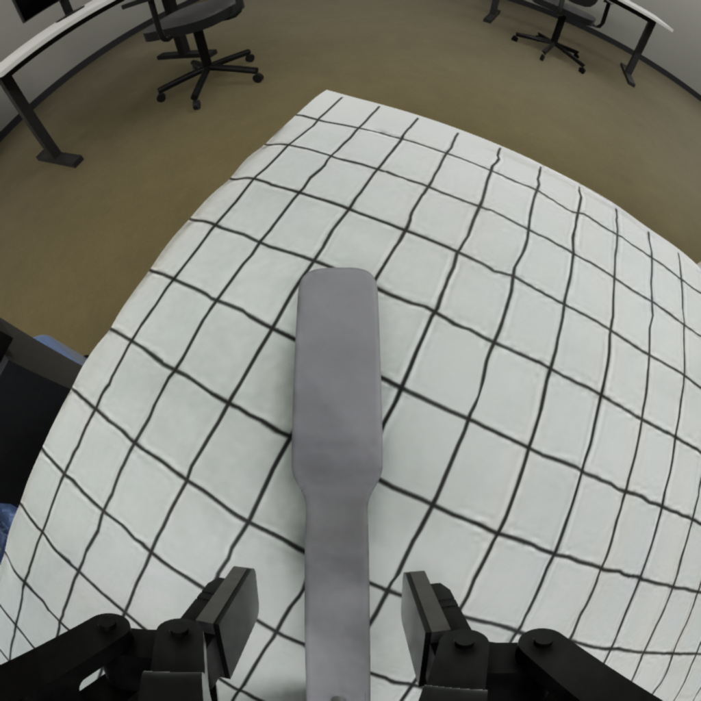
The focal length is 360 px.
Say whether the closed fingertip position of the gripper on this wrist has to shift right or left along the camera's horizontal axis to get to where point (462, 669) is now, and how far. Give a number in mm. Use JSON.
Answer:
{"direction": "right", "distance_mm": 31}

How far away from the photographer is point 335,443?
0.448 feet

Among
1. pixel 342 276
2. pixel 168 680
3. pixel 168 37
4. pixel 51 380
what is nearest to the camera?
pixel 168 680

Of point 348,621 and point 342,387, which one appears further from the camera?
point 342,387

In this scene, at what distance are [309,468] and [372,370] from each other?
0.047 metres

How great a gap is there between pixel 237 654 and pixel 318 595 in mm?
41

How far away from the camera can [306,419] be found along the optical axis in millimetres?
140

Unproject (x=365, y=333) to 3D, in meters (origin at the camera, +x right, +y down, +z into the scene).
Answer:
(0.007, -0.007, 0.153)

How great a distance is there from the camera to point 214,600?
0.078 m

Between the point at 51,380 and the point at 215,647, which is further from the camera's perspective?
the point at 51,380

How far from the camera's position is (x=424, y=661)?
0.066 meters

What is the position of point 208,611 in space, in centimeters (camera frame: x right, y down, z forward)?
(-3.8, 7.0, 7.3)

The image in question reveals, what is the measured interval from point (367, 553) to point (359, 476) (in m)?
0.031

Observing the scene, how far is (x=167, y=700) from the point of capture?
0.111 feet

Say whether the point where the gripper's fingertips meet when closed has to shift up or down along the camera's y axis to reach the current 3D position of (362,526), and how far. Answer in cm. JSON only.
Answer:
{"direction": "up", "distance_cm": 1.8}

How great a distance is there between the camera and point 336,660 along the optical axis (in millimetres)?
97

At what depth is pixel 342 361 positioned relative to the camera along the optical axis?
14.8 centimetres

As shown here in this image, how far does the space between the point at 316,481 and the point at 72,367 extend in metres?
0.403

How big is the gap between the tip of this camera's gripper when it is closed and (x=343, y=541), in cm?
2.4

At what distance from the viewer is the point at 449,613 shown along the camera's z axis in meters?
0.080

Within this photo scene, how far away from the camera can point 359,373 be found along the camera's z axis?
14.6 cm

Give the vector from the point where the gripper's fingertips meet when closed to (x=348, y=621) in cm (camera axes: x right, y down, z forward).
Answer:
(0.7, 1.6, 0.5)

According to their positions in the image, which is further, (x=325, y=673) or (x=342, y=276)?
(x=342, y=276)

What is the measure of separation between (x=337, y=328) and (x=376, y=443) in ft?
0.169

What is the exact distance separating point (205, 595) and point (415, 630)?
63mm

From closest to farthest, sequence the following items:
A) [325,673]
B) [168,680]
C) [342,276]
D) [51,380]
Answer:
[168,680]
[325,673]
[342,276]
[51,380]

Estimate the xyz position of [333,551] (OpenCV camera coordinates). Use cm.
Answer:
(-0.6, 7.4, 11.6)
